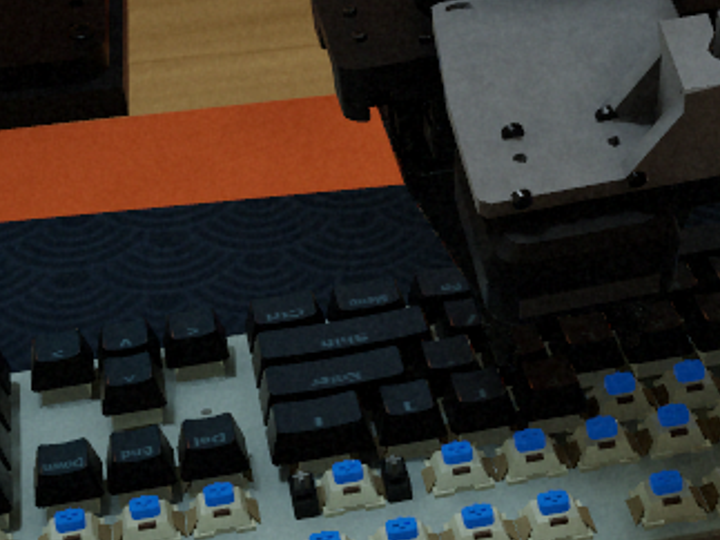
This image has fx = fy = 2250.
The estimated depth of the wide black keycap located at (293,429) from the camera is 58 cm.
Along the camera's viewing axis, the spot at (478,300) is 55 cm out.
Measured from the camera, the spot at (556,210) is 46 cm away.
